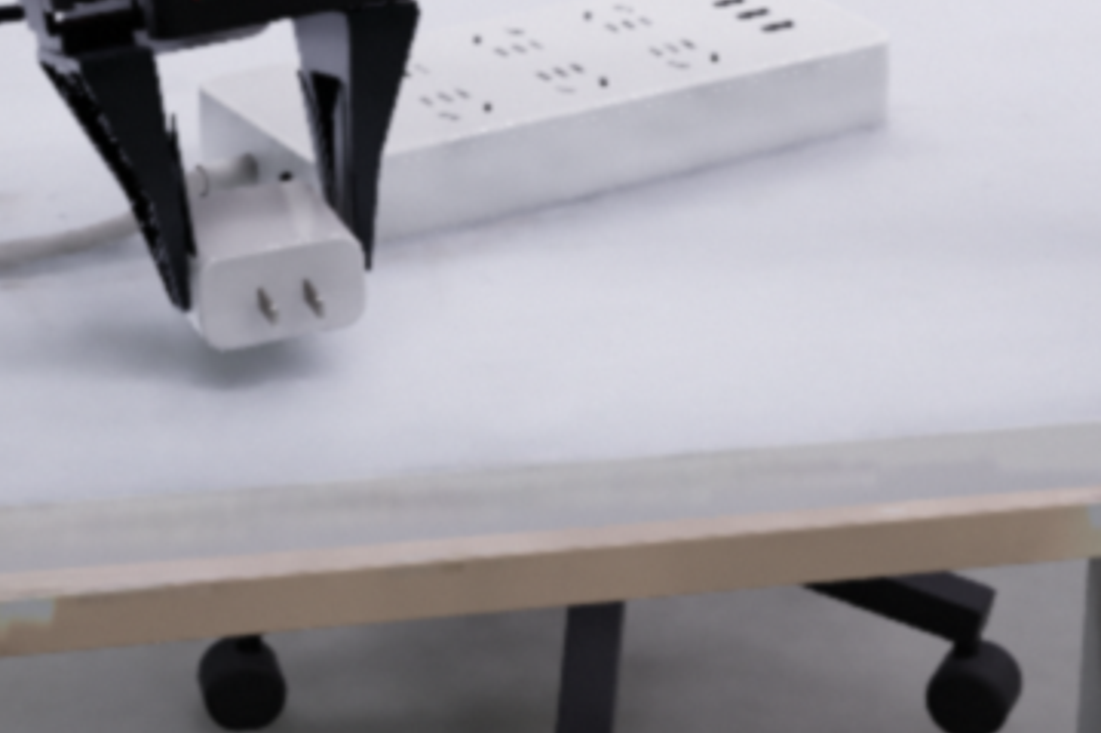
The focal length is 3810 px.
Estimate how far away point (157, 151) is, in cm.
102.3
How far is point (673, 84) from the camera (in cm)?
119.0
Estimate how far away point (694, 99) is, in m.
1.19
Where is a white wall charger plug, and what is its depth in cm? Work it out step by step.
Position in the image: (259, 274)
Edges: (190, 277), (361, 246)
Apparent size = √((361 − 190)² + (277 − 246)²) = 174 px
True size ≈ 4.8 cm
Distance from the camera = focal length × true size / apparent size = 3810 × 4.8 / 174 = 105.1 cm
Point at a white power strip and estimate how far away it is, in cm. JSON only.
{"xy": [544, 127], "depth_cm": 116.3}
